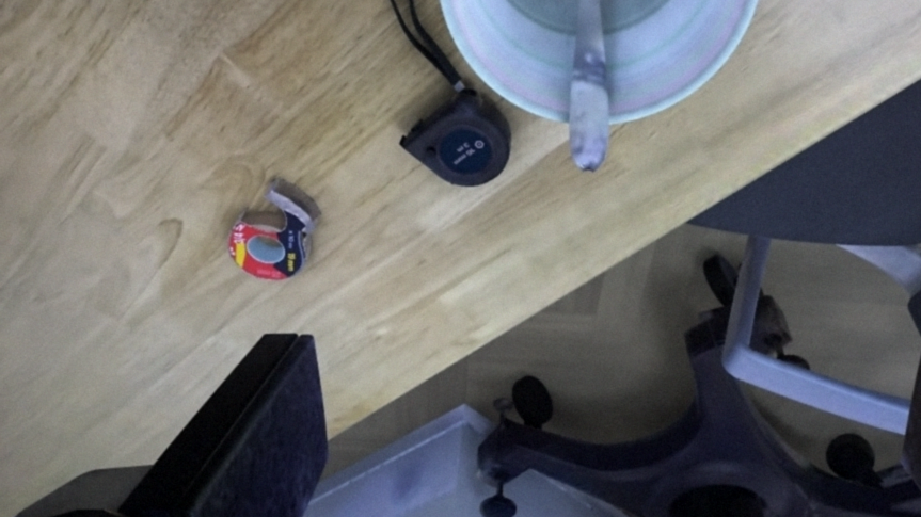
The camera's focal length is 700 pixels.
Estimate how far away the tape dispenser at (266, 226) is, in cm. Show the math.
True size ≈ 6.0 cm
Opposite edges: (241, 212), (310, 251)
Size in pixels = sqrt((310 - 241)^2 + (251 - 212)^2) = 79 px
Depth = focal length * true size / size in pixels = 700 * 6.0 / 79 = 53.2 cm
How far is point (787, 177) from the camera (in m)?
0.802
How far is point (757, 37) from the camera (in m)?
0.464
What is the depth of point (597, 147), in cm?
21.8
